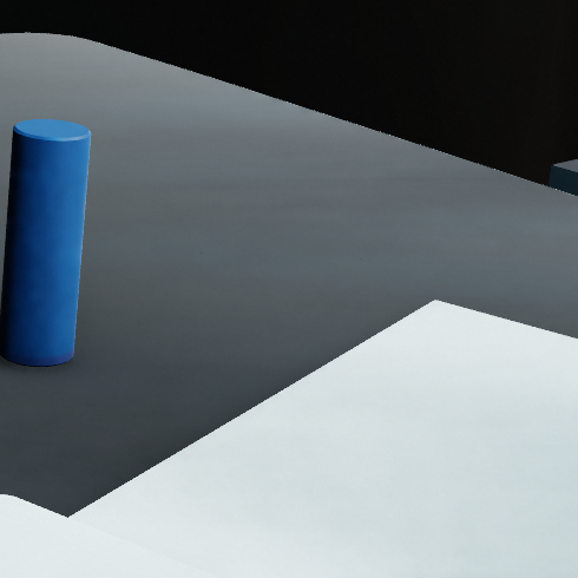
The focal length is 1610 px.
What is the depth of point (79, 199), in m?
0.329
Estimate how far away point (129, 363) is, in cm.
34.0
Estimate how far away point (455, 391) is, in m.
0.325
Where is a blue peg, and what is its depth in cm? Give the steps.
Location: (44, 307)
Edge pixels: (35, 366), (52, 119)
Size in the image = √((52 - 35)² + (366 - 119)²) = 248 px
True size ≈ 5.1 cm
Distance = focal length × true size / size in the image = 1610 × 5.1 / 248 = 33.1 cm
